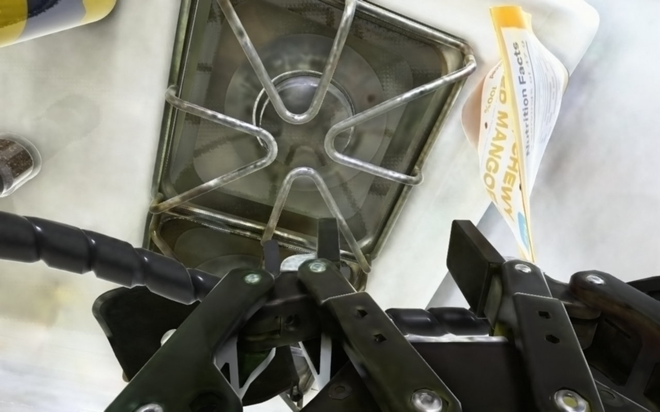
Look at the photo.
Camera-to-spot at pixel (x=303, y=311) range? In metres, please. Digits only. 0.121
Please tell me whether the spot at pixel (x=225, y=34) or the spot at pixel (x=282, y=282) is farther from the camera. spot at pixel (x=225, y=34)
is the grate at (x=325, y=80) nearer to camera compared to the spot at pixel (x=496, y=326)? nope
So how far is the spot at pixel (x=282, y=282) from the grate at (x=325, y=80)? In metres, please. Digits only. 0.210
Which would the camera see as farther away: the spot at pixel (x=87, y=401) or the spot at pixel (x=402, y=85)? spot at pixel (x=87, y=401)
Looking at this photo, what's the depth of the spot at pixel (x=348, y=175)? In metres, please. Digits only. 0.409
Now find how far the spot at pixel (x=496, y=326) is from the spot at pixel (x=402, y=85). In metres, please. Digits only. 0.281
